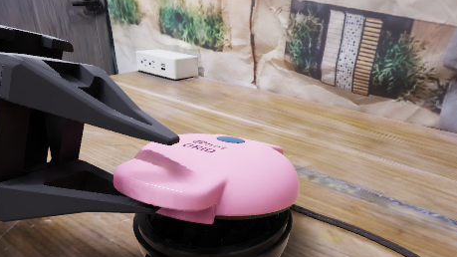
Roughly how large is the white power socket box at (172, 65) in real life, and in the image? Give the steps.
Physical size ≈ 15.3 cm
Opposite edges: (136, 59), (198, 70)
Size in pixels = √((198 - 136)² + (70 - 59)²) = 63 px
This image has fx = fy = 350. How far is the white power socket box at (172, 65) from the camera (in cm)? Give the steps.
Distance = focal length × physical size / size in pixels = 350 × 15.3 / 63 = 85.0 cm
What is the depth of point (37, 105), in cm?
16.3
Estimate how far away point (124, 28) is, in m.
0.94
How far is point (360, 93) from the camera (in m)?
0.61
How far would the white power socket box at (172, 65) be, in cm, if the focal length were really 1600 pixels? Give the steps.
Distance = focal length × physical size / size in pixels = 1600 × 15.3 / 63 = 388.6 cm
